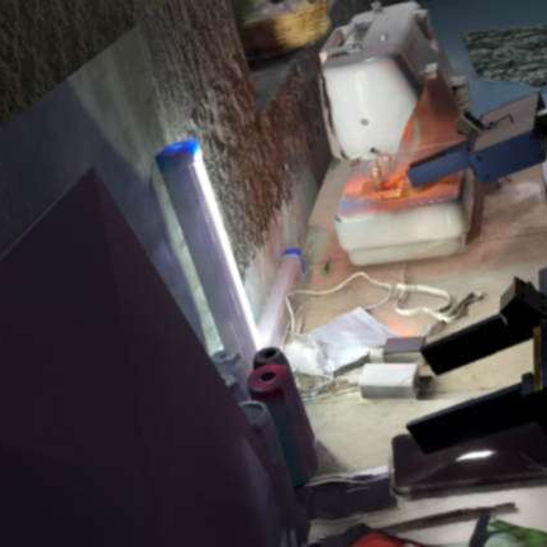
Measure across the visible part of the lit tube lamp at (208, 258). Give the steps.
Real span ≈ 4.3 cm
Edge pixels: (193, 264), (231, 251)
Span in the image = √((231 - 193)² + (264 - 251)²) = 40 px
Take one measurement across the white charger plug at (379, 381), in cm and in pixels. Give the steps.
Real span ≈ 8.9 cm
Edge pixels: (348, 381), (431, 381)
Span in the image = 431 - 348 = 83 px
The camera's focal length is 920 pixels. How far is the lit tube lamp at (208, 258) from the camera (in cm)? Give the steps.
Distance = focal length · real span / span in the image = 920 · 4.3 / 40 = 98.9 cm
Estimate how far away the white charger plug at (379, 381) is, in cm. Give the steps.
Distance = focal length · real span / span in the image = 920 · 8.9 / 83 = 98.7 cm
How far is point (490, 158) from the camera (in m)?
1.15
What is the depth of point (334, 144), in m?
1.26
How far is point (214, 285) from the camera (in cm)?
96.2
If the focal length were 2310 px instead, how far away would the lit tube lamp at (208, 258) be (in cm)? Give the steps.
Distance = focal length · real span / span in the image = 2310 · 4.3 / 40 = 248.3 cm
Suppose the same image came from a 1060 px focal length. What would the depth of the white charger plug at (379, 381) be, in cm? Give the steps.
Distance = focal length · real span / span in the image = 1060 · 8.9 / 83 = 113.7 cm
